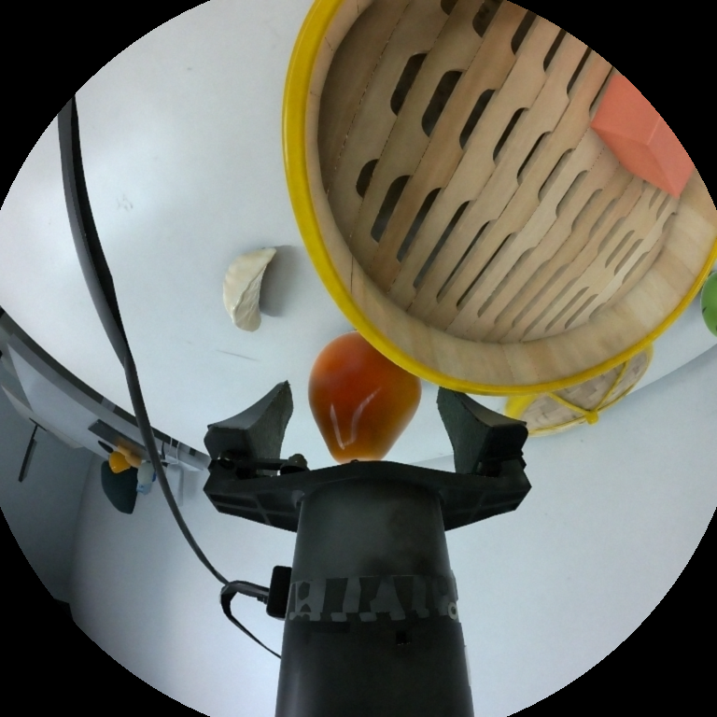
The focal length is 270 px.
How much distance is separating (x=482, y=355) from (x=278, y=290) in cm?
13.2

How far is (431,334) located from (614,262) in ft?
0.415

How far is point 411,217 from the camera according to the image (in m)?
0.098

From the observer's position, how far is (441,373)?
0.398ft

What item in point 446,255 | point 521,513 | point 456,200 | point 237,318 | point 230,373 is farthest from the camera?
point 521,513

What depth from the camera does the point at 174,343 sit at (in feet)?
0.655

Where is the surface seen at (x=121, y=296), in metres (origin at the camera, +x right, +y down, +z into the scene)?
(-0.194, -0.051, 0.154)

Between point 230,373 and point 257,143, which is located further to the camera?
point 230,373

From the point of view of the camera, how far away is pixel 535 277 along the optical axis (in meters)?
0.117

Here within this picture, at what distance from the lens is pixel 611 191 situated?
69 mm

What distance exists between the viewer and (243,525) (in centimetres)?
52.9

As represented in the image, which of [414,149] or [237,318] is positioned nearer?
[414,149]

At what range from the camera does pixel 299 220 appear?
6.3 centimetres

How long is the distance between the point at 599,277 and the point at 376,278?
0.136m

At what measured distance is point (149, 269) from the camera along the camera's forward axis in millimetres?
139

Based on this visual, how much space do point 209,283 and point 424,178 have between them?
143mm

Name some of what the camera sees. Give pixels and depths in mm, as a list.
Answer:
- white dumpling (241,288): 127 mm
- bamboo steamer (591,309): 128 mm

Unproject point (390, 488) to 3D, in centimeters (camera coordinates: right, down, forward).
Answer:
(1.0, 4.2, 7.9)
